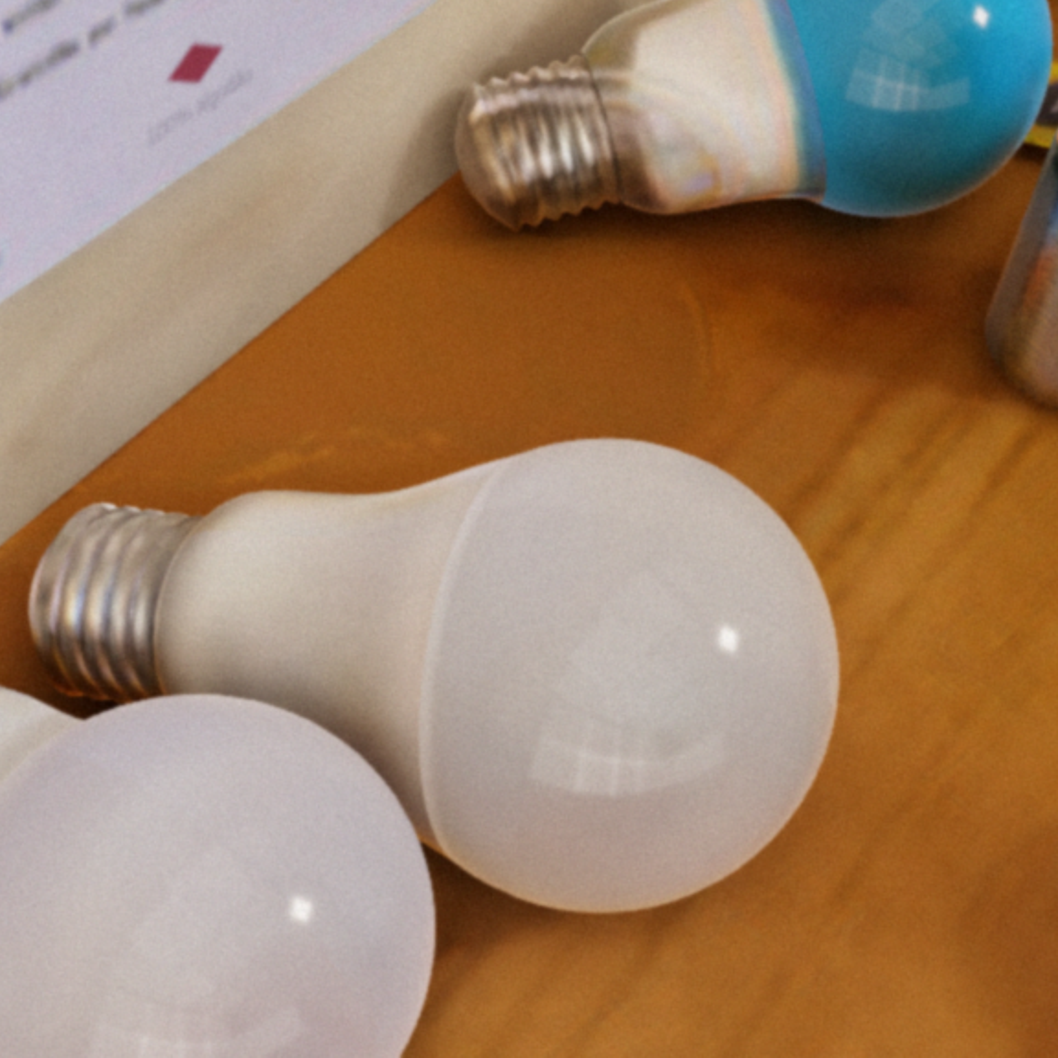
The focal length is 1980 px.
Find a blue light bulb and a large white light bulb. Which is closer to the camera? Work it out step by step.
Blue light bulb: at (706, 94), depth ~ 32.8 cm
Large white light bulb: at (597, 737), depth ~ 22.1 cm
Compare the depths: 22.1 < 32.8
Answer: large white light bulb
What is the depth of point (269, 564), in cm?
24.4
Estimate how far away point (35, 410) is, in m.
0.279
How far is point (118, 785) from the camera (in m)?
0.203
